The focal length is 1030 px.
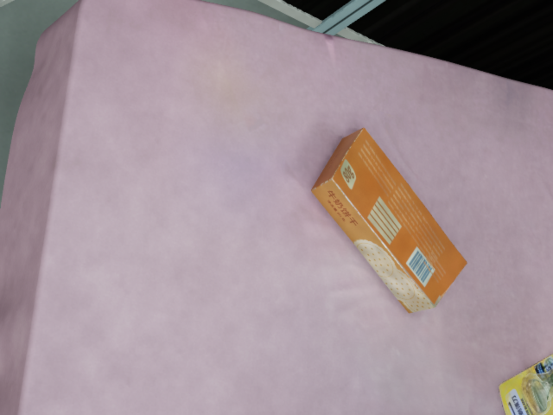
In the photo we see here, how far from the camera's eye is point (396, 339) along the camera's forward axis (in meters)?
1.272

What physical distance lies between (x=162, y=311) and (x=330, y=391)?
228mm

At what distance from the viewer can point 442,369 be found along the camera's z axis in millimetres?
1296

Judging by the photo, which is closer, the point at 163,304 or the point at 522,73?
the point at 163,304

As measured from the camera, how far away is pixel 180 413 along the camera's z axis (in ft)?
3.645

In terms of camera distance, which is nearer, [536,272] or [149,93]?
[149,93]

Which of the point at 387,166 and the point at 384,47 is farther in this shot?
the point at 384,47

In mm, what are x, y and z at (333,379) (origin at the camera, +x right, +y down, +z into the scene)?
(68, 202, 1215)

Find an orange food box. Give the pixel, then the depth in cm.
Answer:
(382, 216), 124.0 cm

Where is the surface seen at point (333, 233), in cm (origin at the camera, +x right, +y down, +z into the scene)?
(7.0, 3.1, 126.1)

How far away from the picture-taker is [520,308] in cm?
138.3

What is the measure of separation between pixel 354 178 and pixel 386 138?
4.92 inches

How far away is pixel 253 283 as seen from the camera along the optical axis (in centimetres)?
119.1

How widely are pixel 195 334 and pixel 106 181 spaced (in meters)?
0.194

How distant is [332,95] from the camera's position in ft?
4.286

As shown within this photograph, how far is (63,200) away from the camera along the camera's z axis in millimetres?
1099

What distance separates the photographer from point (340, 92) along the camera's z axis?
4.310 ft

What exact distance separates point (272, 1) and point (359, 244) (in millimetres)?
846
